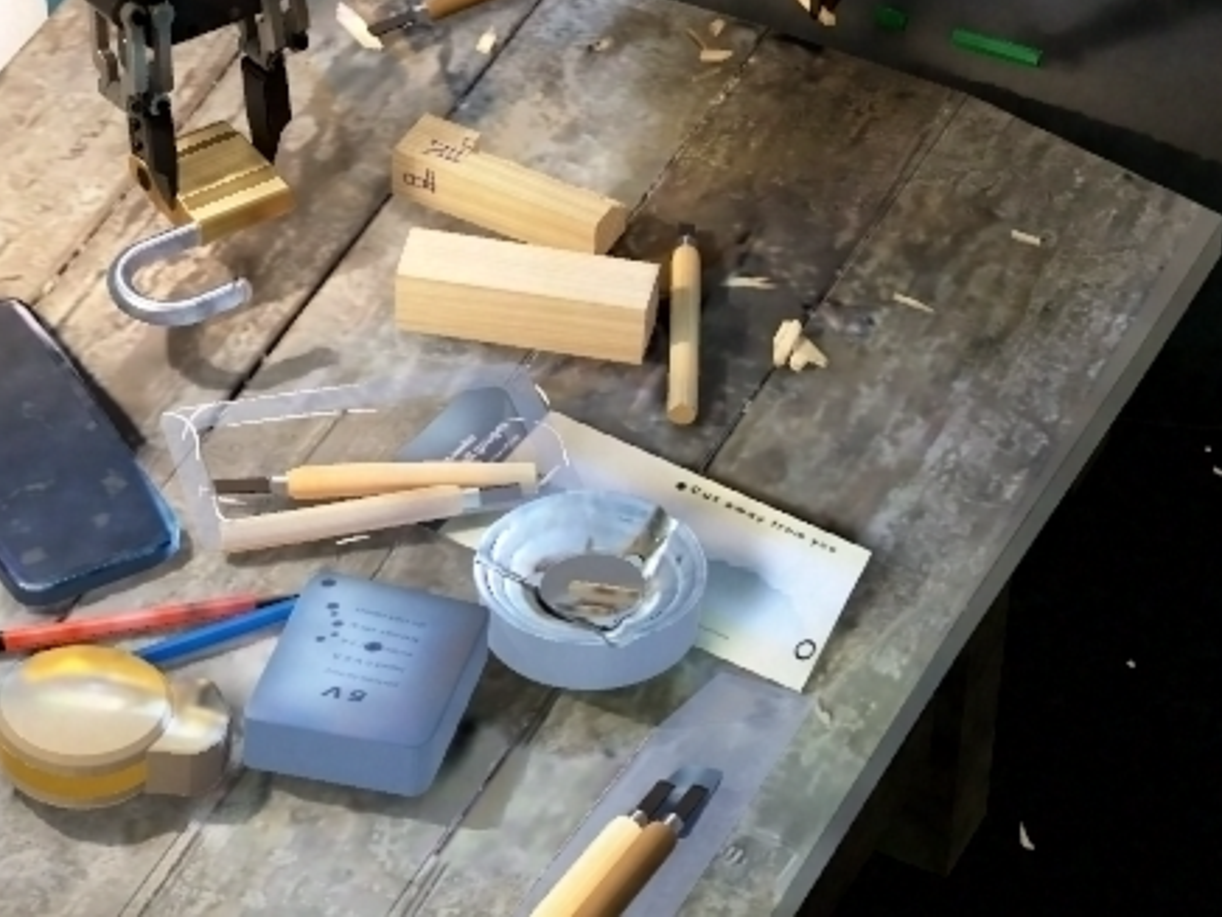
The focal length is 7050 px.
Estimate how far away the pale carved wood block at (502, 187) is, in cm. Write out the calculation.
Actual size: about 10.6 cm
Edge pixels: (395, 147), (623, 232)
Apparent size = sqrt((623 - 395)^2 + (232 - 147)^2) = 243 px
Distance from the camera = focal length * actual size / apparent size = 7050 * 10.6 / 243 = 307.5 cm
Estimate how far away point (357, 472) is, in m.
2.912
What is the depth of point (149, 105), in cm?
295.9
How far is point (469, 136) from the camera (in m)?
3.074
